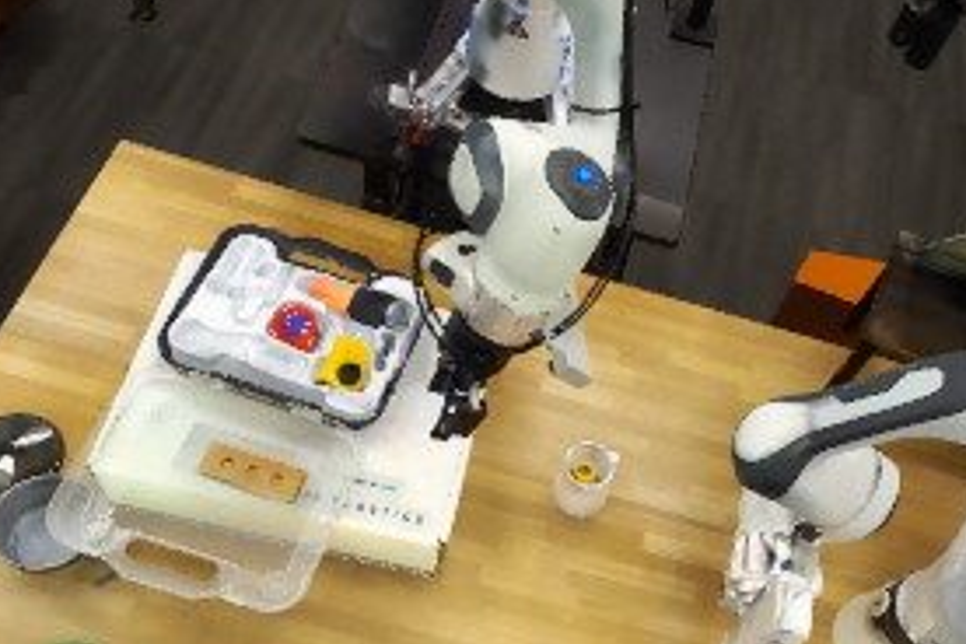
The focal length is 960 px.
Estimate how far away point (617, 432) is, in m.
1.36
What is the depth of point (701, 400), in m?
1.40
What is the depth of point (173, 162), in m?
1.47
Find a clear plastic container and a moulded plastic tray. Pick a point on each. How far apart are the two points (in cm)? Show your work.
Clear plastic container: at (257, 537), depth ≈ 109.1 cm
Moulded plastic tray: at (201, 337), depth ≈ 116.0 cm
Gap in the image plane ≈ 25.1 cm
Depth gap = 116.0 - 109.1 = 6.9 cm
Total distance = sqrt(gap in the image plane^2 + depth gap^2) = sqrt(25.1^2 + 6.9^2) = 26.0 cm
